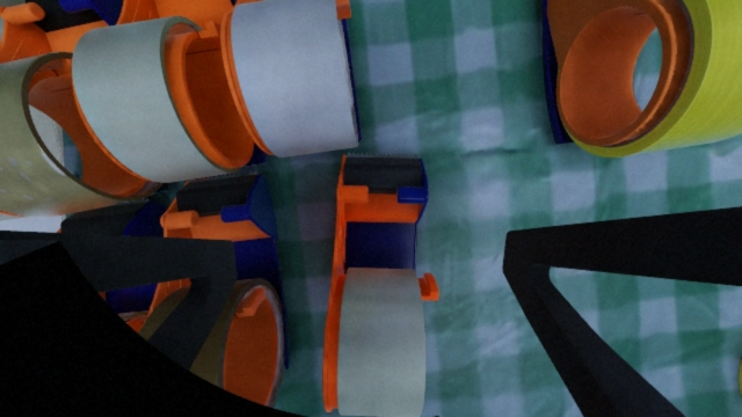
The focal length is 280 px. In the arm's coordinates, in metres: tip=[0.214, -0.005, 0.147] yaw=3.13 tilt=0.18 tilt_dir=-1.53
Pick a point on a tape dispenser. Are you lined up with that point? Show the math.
Tape dispenser: at (228, 66)
Going straight down, the gripper lands at: (371, 220)
Gap right in the image ≈ -0.064 m
Gap up in the image ≈ 0.078 m
Image right, in the arm's axes = (cos(yaw), sin(yaw)) = (cos(3.13), sin(3.13)) = (-1.000, 0.012)
Image up, in the arm's axes = (-sin(yaw), cos(yaw)) = (-0.012, -1.000)
Move = gap right × image right + gap up × image up = -0.064 × (-1.000, 0.012) + 0.078 × (-0.012, -1.000) = (0.063, -0.079) m
Target = tip + move = (0.214, -0.005) + (0.063, -0.079) = (0.277, -0.084) m
Distance to move = √(0.063² + (-0.079)²) = 0.101 m
Lined up (within 0.02 m)? 0.101 ≥ 0.02, so no
